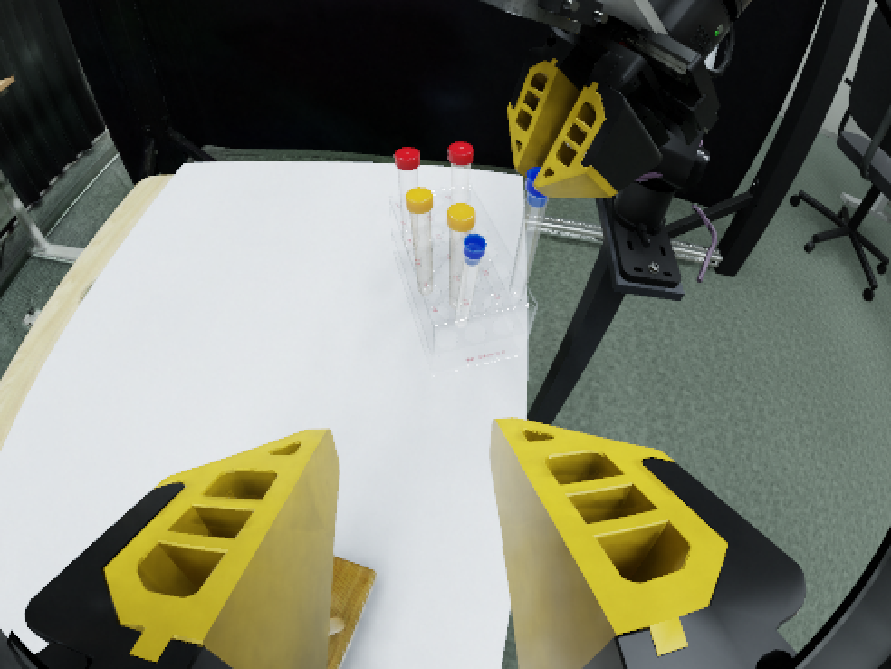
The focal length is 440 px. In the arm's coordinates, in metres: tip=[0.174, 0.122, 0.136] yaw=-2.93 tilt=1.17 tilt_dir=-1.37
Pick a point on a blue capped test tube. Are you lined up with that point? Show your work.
Blue capped test tube: pixel (536, 218)
Spot straight below the gripper: (417, 551)
Error right in the image ≈ 0.077 m
Error up in the image ≈ 0.153 m
Image right, in the arm's axes = (cos(yaw), sin(yaw)) = (cos(-2.93), sin(-2.93)) = (-0.978, -0.210)
Image up, in the arm's axes = (-sin(yaw), cos(yaw)) = (0.210, -0.978)
Move = error right · image right + error up · image up = 0.077 · (-0.978, -0.210) + 0.153 · (0.210, -0.978) = (-0.043, -0.166) m
Target = tip + move = (0.174, 0.122) + (-0.043, -0.166) = (0.131, -0.044) m
Distance to move = √((-0.043)² + (-0.166)²) = 0.171 m
Lined up (within 0.02 m)? 0.171 ≥ 0.02, so no
